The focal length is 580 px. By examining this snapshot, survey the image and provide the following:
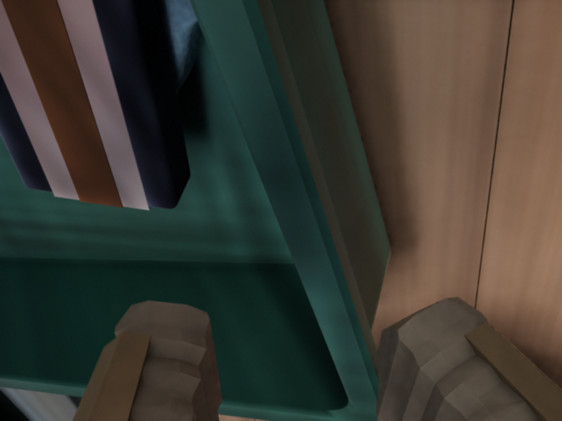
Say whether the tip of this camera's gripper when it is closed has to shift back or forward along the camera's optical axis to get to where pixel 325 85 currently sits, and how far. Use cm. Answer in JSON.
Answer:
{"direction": "forward", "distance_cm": 6.6}

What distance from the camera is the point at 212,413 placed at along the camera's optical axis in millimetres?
113

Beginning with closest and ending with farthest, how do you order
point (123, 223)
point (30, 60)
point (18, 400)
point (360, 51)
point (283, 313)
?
point (30, 60) < point (360, 51) < point (283, 313) < point (123, 223) < point (18, 400)

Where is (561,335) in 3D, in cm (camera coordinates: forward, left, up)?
(27.9, -13.5, -6.0)

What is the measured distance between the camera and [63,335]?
0.969 feet

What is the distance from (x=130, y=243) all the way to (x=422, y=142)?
0.17 metres

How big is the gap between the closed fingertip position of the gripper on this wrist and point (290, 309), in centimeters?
15.0

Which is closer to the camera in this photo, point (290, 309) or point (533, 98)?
point (533, 98)

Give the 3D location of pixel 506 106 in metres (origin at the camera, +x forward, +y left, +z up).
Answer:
(0.199, -0.077, 0.036)

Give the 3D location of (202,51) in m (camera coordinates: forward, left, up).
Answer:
(0.208, 0.028, 0.057)

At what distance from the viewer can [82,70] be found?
0.18m

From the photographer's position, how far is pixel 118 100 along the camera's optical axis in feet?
0.60

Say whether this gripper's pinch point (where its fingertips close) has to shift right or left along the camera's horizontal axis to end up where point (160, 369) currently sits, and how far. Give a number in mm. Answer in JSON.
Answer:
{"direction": "left", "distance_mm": 21}

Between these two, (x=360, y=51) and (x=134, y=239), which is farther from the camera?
(x=134, y=239)

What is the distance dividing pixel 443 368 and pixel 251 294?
19.2 cm

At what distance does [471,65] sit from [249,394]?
0.513ft

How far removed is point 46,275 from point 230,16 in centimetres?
25.8

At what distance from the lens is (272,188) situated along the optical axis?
14.6 cm

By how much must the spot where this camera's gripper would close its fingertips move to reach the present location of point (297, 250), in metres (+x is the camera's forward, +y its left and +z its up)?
(0.042, -0.003, 0.011)

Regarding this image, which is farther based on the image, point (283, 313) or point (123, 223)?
point (123, 223)

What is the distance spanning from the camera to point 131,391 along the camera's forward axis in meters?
0.09

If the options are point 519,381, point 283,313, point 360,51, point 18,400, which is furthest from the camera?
point 18,400

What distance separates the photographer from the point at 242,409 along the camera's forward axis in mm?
245

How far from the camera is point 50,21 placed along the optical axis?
0.17 m

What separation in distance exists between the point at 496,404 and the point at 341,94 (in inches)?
5.25

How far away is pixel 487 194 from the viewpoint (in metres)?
0.23

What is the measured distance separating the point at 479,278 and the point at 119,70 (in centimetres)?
18.2
